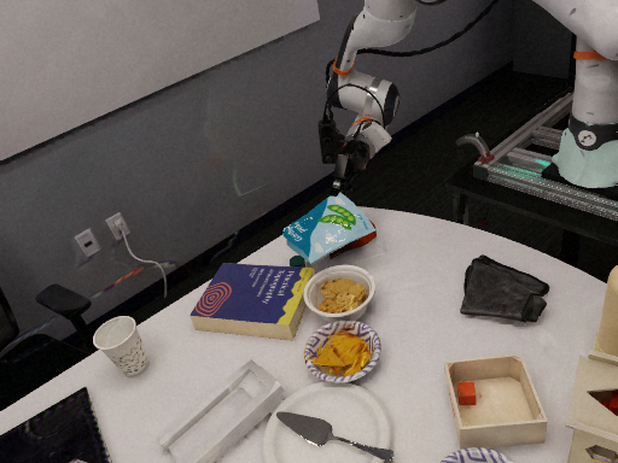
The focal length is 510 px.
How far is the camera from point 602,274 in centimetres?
189.6

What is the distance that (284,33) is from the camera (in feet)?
7.806

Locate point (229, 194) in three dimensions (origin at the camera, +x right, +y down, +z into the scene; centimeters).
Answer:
(-39.2, -18.2, 254.3)

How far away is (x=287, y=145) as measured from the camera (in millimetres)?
2660

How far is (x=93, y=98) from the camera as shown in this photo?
195.3 cm

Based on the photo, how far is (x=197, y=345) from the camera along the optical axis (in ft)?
3.722

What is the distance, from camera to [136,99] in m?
2.059

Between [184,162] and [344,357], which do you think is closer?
[344,357]

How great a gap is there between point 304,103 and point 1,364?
1.753 m

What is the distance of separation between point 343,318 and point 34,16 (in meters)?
1.512

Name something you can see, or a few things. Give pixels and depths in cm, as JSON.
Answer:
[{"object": "metal utensil", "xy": [322, 429], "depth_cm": 90.2}, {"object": "blue snack bag", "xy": [343, 217], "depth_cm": 116.2}, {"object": "blue book", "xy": [223, 303], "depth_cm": 115.9}, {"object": "wooden open box", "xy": [502, 379], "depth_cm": 91.4}, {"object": "black towel", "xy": [519, 298], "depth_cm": 99.8}, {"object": "white plastic tray", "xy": [205, 425], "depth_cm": 94.2}]

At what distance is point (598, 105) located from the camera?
97.4 centimetres

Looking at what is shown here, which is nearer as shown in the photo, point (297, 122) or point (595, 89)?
point (595, 89)

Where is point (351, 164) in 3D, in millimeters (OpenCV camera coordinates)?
(105, -164, 1254)

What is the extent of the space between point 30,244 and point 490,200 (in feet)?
5.701

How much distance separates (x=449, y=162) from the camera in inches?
115.03

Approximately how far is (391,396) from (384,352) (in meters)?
0.101

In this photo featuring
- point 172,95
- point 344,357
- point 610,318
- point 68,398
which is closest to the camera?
point 610,318
